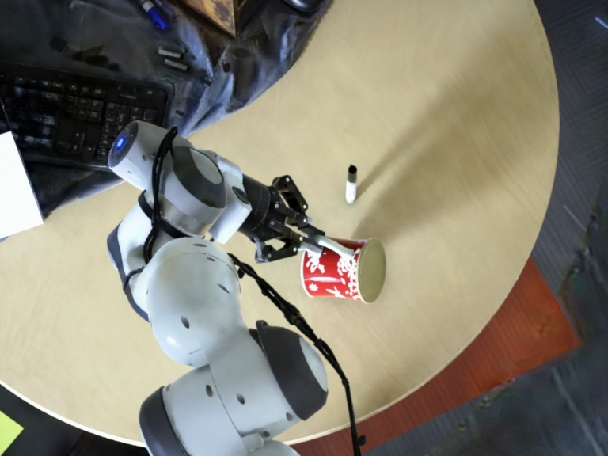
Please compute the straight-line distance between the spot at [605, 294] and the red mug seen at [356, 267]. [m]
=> around 1.00 m
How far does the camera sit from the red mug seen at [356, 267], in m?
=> around 2.53 m
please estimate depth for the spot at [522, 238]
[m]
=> around 2.67 m
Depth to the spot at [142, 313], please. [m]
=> around 2.15 m
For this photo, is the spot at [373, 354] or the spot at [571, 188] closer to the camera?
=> the spot at [373, 354]
